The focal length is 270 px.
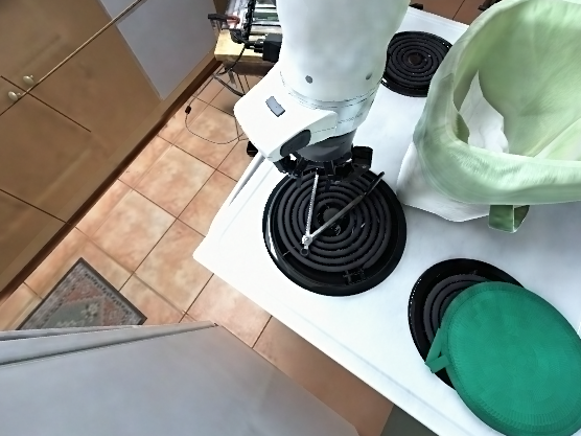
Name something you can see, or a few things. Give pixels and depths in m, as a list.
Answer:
- utensil [307,236]: 0.441 m
- green disc [505,336]: 0.392 m
- large coil stove burner [339,269]: 0.435 m

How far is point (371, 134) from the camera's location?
53.0cm

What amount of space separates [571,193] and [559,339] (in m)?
0.261

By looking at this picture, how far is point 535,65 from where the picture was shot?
1.263 ft

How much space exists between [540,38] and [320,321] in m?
0.489

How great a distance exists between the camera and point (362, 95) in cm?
20.9

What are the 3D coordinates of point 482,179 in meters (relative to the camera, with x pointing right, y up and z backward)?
(0.180, 0.037, -0.259)

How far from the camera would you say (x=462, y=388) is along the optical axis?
375 millimetres

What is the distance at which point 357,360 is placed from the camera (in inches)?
15.66

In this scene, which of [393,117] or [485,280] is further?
[393,117]

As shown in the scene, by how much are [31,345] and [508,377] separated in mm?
657

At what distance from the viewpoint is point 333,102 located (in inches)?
8.18

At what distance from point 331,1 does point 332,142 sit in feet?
0.442

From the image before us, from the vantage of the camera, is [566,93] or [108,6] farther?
[108,6]

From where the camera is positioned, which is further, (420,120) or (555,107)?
(555,107)

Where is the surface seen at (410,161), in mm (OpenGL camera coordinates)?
(173, 83, -395)

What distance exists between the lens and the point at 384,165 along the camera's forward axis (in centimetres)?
50.6

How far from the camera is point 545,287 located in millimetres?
430
